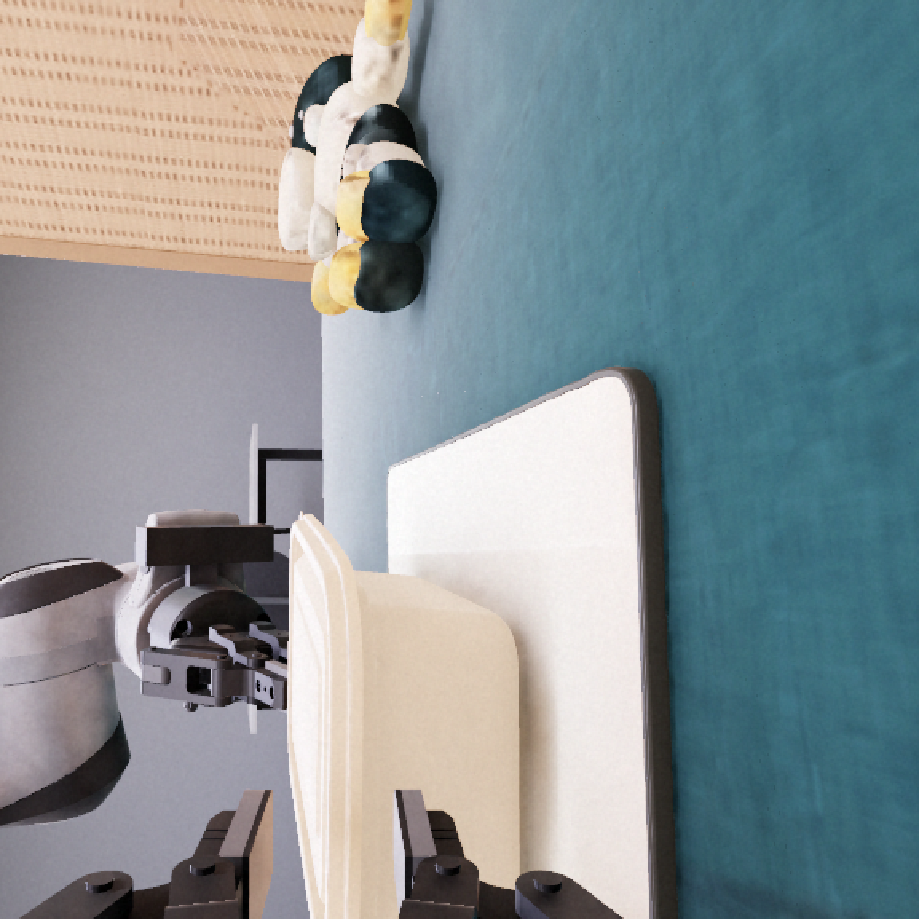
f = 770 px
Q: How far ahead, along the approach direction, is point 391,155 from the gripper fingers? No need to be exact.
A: 19 cm
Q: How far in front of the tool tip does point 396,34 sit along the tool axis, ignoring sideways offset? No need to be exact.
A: 21 cm
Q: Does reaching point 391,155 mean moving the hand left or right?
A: Right
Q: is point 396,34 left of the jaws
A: No
